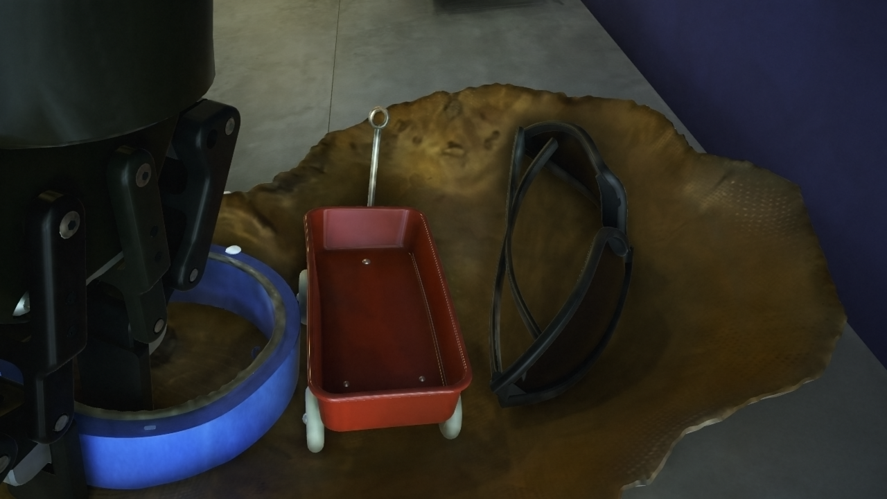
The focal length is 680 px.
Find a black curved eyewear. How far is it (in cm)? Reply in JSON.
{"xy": [560, 354], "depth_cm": 23.1}
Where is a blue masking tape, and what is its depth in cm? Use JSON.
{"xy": [171, 436], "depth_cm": 19.7}
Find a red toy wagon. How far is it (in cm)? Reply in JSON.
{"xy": [386, 361], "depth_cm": 22.9}
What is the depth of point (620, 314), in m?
0.26
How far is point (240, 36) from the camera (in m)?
0.62
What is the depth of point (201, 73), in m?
0.14
